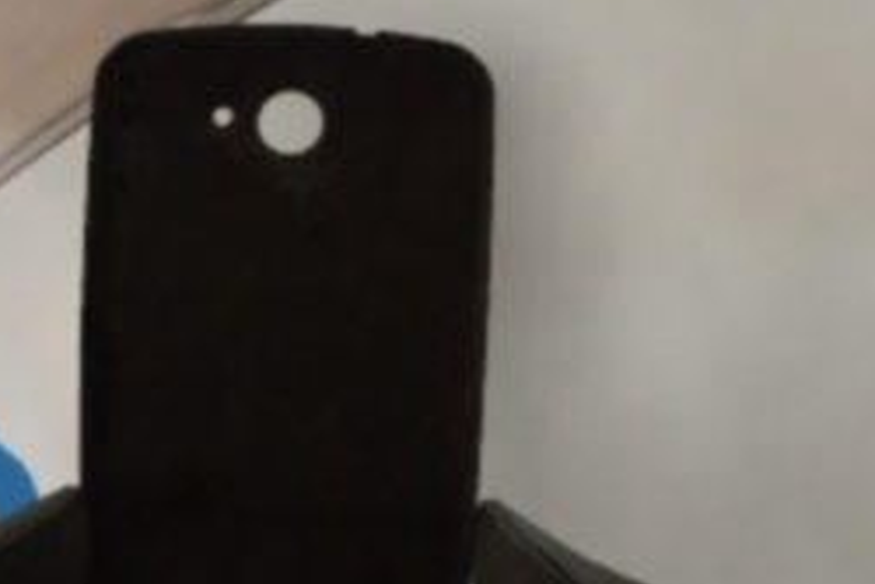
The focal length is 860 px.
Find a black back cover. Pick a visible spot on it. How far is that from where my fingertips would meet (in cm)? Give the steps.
Where the fingertips would meet: at (277, 487), depth ≈ 14.2 cm
Black back cover: at (362, 288), depth ≈ 14.9 cm
Forward = object depth − fingertip depth = 14.9 − 14.2 = 0.7 cm
Right of the fingertips ≈ 1.4 cm
Down from the fingertips ≈ -3.3 cm
Total distance = √(forward² + right² + down²) = √(0.7² + 1.4² + (-3.3)²) = 3.7 cm
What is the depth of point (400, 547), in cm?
15.1
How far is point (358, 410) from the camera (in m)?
0.150
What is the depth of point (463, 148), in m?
0.149
